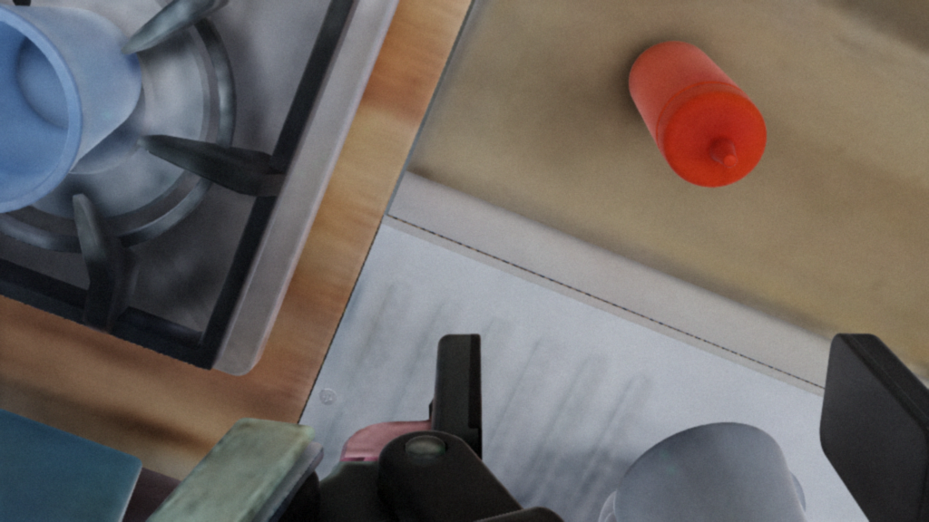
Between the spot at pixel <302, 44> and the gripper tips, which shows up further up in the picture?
In the picture, the spot at pixel <302, 44> appears further up.
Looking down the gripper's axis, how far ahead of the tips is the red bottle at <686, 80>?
17.6 cm forward.
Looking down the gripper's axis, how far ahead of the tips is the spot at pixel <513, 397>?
16.2 cm forward.
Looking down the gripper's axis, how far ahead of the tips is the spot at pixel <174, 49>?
14.4 cm forward.
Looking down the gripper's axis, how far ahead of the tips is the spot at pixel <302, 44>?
14.8 cm forward.
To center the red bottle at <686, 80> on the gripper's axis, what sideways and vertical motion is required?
Move the gripper 3.9 cm right and 2.5 cm up.
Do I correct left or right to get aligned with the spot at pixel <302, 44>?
Left for the spot at pixel <302, 44>.
